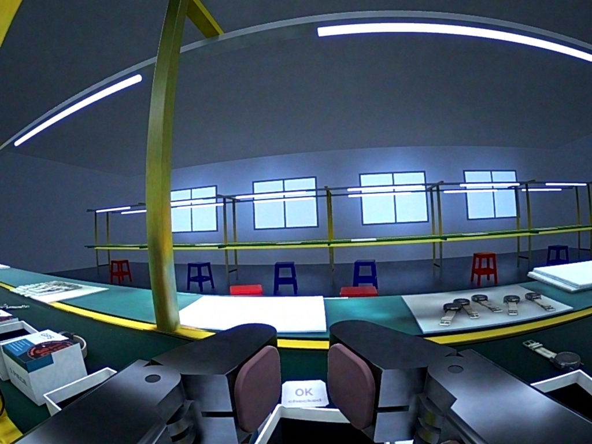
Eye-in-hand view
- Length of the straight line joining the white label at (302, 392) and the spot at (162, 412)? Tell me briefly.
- approx 7.5 centimeters
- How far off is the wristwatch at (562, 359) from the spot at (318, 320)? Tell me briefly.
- Best guess: 49.0 centimeters.
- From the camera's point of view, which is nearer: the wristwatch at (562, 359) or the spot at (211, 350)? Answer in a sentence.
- The spot at (211, 350) is closer to the camera.
